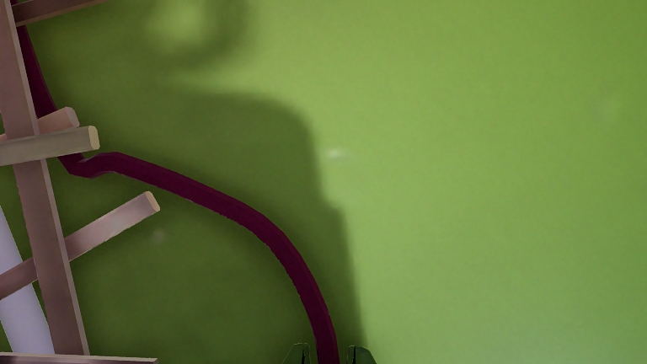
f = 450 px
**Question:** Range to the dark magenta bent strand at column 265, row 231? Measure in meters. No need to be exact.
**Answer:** Roughly 0.09 m from the viewpoint.

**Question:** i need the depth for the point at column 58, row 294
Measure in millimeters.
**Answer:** Roughly 86 mm from the viewpoint.

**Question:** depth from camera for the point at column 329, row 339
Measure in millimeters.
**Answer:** About 93 mm from the camera.

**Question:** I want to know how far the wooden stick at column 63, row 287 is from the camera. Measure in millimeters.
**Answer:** It's roughly 85 mm from the lens.

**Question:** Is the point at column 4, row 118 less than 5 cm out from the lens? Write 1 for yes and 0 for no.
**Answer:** 0

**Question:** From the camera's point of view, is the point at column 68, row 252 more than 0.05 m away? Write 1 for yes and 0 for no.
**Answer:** 1

